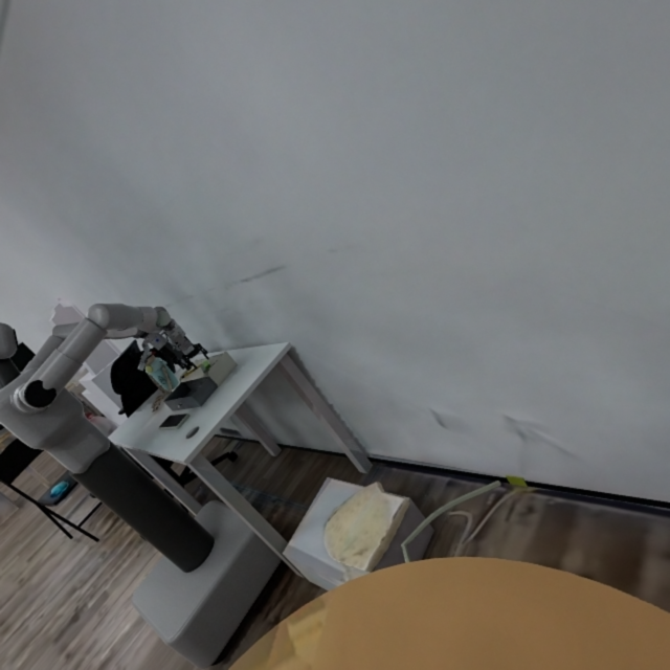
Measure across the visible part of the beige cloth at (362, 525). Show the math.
Actual size ≈ 27.7 cm
Endpoints: (339, 562), (384, 491)
Size in pixels = √((384 − 339)² + (562 − 491)²) = 84 px
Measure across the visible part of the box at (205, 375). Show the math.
Actual size ≈ 33.7 cm
Endpoints: (172, 410), (227, 352)
Size in pixels = √((227 − 172)² + (410 − 352)²) = 80 px
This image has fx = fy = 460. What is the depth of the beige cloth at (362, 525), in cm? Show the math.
Depth = focal length × actual size / size in pixels = 460 × 27.7 / 84 = 151.7 cm
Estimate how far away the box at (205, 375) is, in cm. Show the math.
Depth = focal length × actual size / size in pixels = 460 × 33.7 / 80 = 193.8 cm
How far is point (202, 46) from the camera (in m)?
1.12
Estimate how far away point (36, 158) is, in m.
1.98
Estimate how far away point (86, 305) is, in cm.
295.5
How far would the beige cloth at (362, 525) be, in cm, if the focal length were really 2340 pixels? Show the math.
Depth = focal length × actual size / size in pixels = 2340 × 27.7 / 84 = 771.6 cm
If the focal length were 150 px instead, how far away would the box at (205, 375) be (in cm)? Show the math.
Depth = focal length × actual size / size in pixels = 150 × 33.7 / 80 = 63.2 cm
